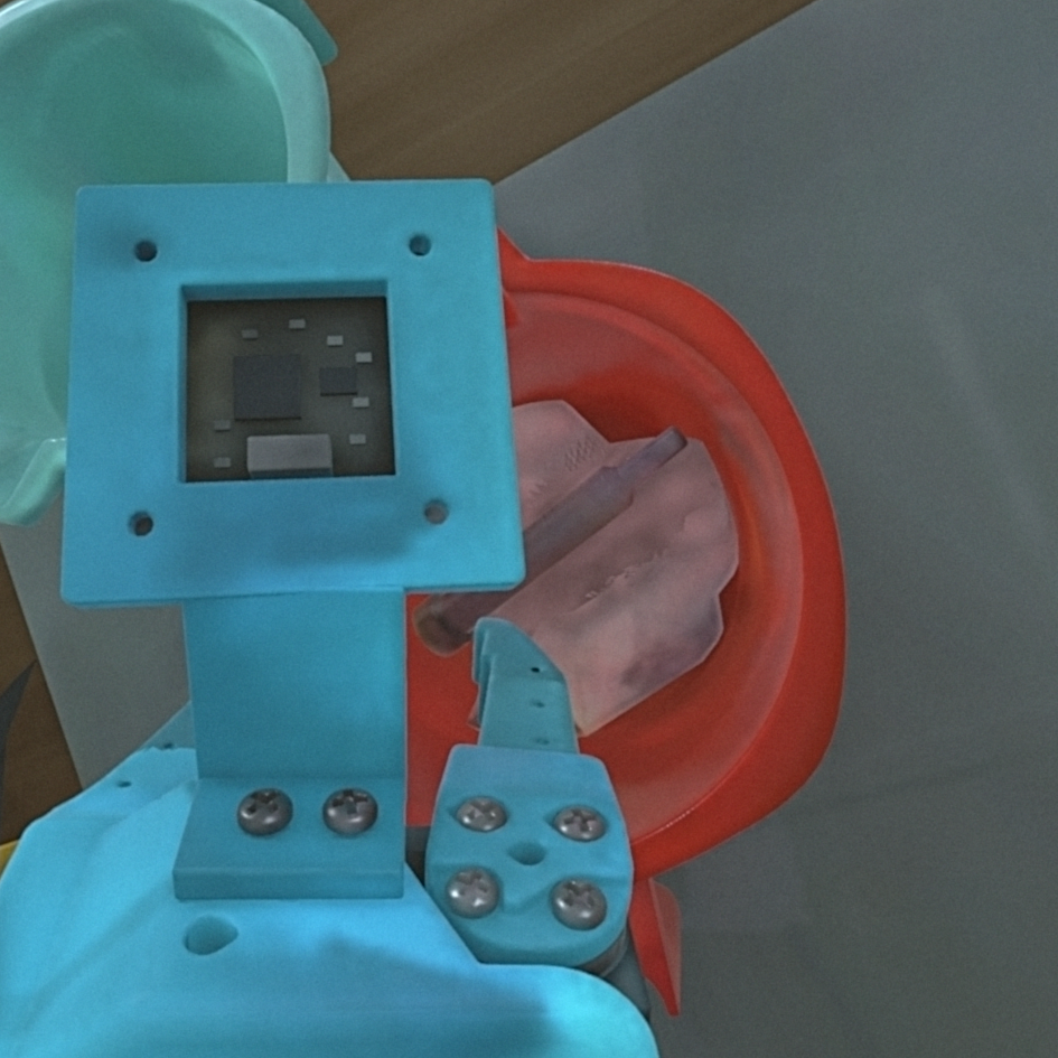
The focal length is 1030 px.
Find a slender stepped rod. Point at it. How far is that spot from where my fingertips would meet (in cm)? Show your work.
Where the fingertips would meet: at (410, 624), depth ~ 18.5 cm
Slender stepped rod: at (436, 618), depth ~ 26.7 cm
Forward = object depth - fingertip depth = 26.7 - 18.5 = 8.2 cm
Right of the fingertips ~ 0.6 cm
Down from the fingertips ~ 1.5 cm
Straight-line distance = sqrt(forward**2 + right**2 + down**2) = sqrt(8.2**2 + 0.6**2 + 1.5**2) = 8.4 cm
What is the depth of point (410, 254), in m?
0.106
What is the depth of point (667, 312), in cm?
20.2
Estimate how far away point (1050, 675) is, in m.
0.275
